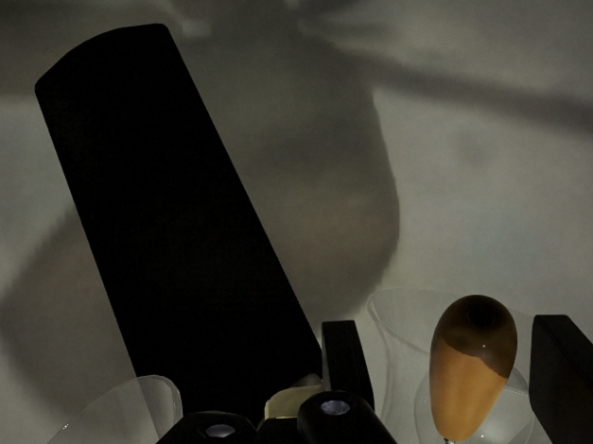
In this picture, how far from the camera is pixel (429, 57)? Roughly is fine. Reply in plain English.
About 50 inches.
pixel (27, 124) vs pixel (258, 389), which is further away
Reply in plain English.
Pixel (27, 124) lies farther out.
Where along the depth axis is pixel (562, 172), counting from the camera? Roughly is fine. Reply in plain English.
Roughly 42 inches from the viewpoint.
